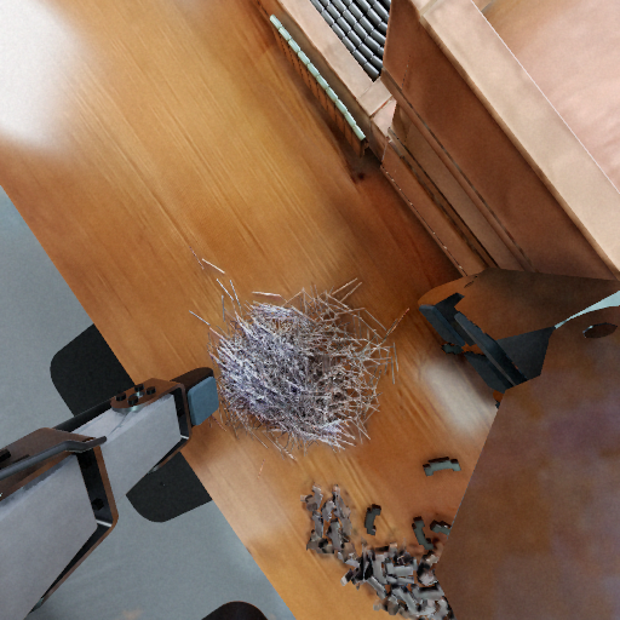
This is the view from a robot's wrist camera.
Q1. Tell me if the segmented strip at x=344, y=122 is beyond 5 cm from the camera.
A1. yes

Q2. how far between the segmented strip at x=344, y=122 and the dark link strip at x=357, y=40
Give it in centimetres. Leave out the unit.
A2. 3.1

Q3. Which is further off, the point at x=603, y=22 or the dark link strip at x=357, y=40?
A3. dark link strip at x=357, y=40

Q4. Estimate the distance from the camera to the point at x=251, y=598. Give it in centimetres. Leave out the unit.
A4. 117.3

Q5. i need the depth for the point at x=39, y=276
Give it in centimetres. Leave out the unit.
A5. 114.4

